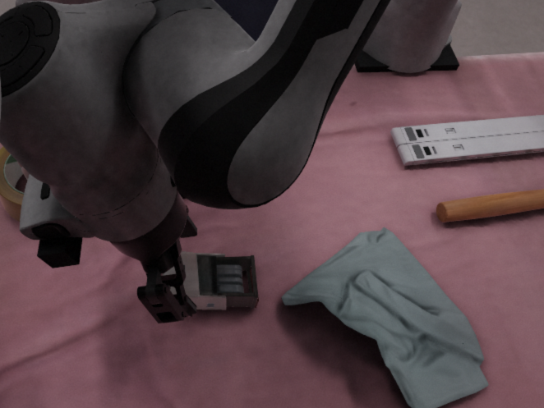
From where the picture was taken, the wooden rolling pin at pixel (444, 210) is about 74 centimetres away.
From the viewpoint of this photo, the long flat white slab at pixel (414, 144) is 80 centimetres away.
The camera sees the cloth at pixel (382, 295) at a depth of 67 centimetres.
